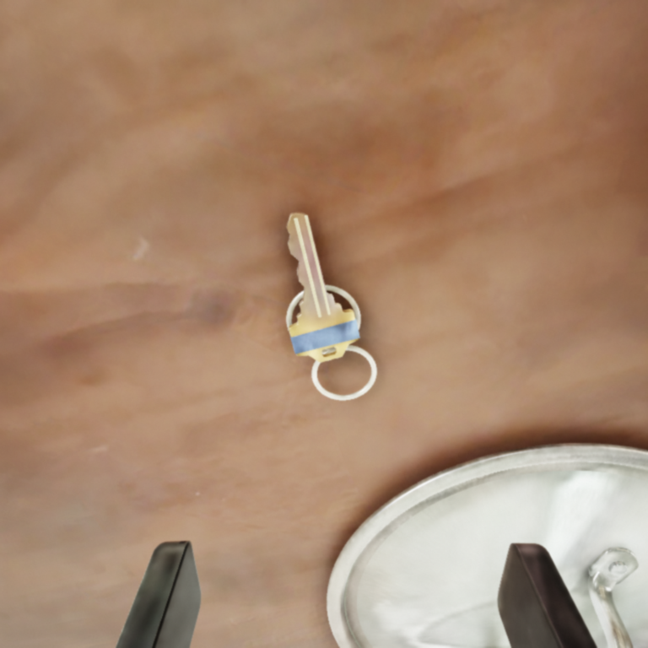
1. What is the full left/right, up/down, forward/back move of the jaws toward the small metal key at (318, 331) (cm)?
0.7 cm to the left, 2.4 cm up and 6.1 cm forward
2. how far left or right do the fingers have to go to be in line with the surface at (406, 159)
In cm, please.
1.9 cm to the right
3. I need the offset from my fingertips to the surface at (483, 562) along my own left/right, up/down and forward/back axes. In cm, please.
6.2 cm to the right, 8.3 cm down and 5.8 cm forward
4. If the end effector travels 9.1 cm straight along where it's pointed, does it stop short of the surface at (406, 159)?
no
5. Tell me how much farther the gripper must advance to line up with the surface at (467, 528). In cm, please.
6.0 cm
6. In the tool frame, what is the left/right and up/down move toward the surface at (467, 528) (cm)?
5.3 cm to the right and 6.6 cm down
